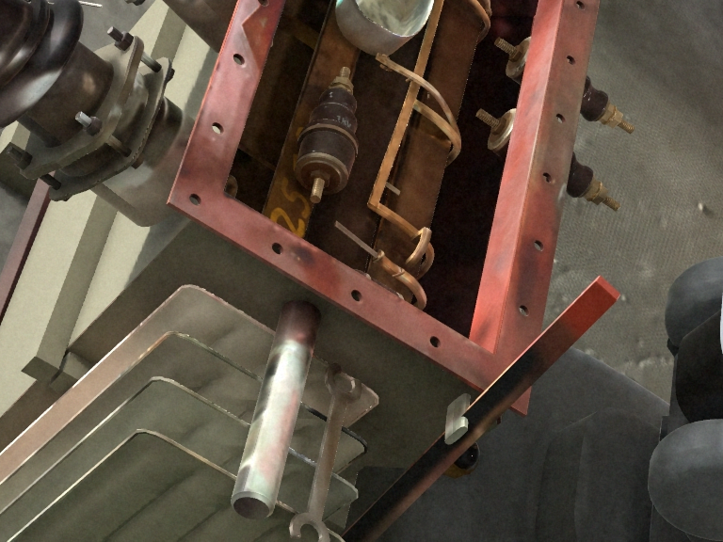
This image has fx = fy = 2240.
distance from the spanner located at [316, 506] to pixel [243, 44] ... 40 cm
pixel [75, 449] depth ... 183 cm
the small insulator located at [327, 114] z distance from camera ... 196 cm
farther target (pixel [445, 211], pixel [216, 139]) ... pixel [445, 211]
camera-to-pixel [713, 485] distance ... 211 cm
